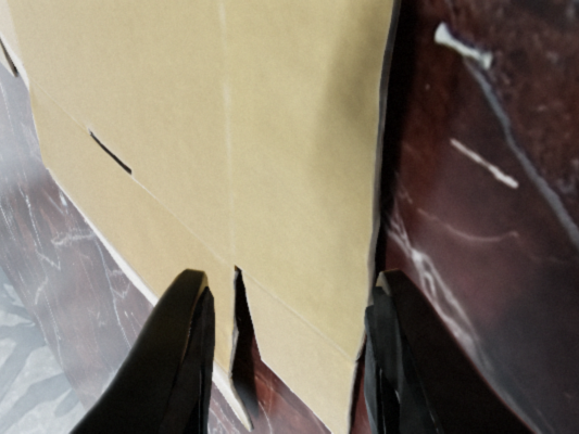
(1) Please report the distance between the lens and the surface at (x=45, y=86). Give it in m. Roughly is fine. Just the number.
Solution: 0.27
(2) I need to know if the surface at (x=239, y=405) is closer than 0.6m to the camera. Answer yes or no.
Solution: yes
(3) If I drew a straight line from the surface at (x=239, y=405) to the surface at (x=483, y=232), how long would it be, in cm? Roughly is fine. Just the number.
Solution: 15
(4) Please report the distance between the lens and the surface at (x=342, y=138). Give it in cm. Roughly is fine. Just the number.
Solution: 14
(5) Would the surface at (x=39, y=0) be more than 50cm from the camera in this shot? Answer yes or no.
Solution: no
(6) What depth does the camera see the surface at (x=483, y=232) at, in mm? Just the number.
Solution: 129
